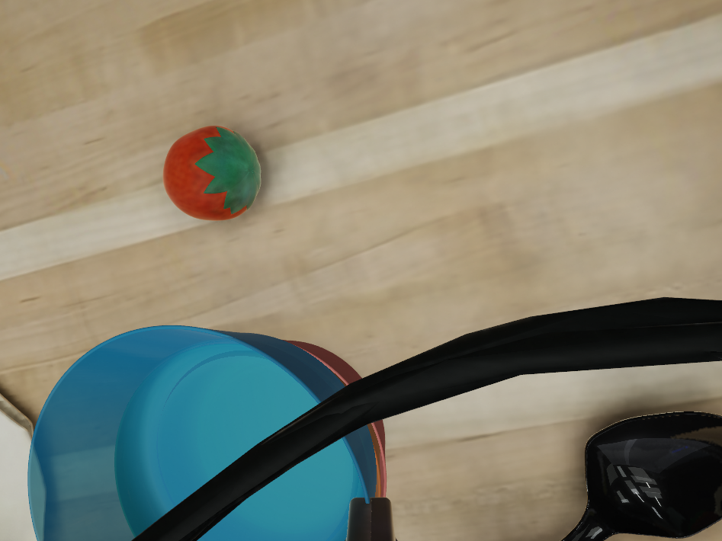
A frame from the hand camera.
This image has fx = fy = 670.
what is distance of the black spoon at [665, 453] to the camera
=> 28.8 centimetres.
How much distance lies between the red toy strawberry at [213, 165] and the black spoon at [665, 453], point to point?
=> 23.4 centimetres.
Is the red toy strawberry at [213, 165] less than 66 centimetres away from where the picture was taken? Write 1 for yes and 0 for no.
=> 1
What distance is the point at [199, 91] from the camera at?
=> 34.0 centimetres.
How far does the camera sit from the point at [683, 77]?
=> 28.0 centimetres.
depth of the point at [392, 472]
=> 33.2 centimetres.
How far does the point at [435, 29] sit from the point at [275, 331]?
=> 16.5 centimetres.
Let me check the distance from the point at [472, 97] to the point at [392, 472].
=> 18.5 centimetres.
